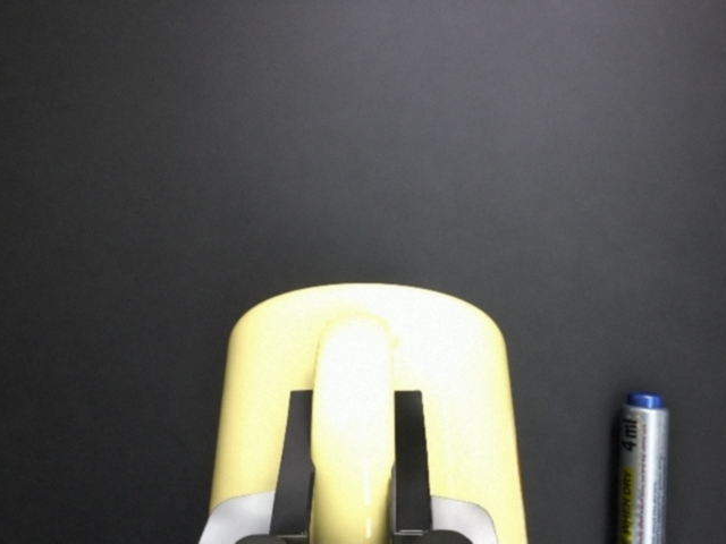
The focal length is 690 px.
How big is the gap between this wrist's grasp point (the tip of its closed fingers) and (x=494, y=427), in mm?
45

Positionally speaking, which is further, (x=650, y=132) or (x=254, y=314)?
(x=650, y=132)

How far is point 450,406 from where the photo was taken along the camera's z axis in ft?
0.560

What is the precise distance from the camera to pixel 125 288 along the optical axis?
0.923ft

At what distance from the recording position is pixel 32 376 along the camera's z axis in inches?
10.98

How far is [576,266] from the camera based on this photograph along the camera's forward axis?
0.282 m

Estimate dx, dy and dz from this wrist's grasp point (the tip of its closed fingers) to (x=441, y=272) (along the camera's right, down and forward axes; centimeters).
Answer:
(3.4, -3.4, 13.1)

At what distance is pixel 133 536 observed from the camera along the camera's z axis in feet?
0.901

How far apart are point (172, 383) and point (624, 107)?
220 millimetres

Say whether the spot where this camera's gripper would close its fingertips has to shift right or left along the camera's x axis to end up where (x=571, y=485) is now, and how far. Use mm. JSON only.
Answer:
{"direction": "right", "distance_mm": 86}

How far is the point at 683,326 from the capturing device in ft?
0.921

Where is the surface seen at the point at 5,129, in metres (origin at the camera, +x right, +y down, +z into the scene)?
(-0.148, -0.059, 0.286)

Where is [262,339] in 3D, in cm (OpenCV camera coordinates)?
(-2.7, 1.8, 18.4)

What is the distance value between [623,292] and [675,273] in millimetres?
23

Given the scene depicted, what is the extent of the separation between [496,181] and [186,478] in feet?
0.573

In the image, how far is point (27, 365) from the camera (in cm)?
27.9

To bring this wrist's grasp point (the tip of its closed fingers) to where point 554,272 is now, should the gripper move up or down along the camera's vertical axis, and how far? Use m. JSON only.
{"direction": "up", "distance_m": 0.034}

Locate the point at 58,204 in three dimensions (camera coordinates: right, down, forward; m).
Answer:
(-0.125, -0.028, 0.284)

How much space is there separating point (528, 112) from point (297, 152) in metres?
0.098

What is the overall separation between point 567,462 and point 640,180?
121 millimetres

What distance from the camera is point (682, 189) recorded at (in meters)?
0.285

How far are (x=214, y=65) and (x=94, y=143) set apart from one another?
59 millimetres

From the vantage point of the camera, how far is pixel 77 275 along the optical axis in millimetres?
282
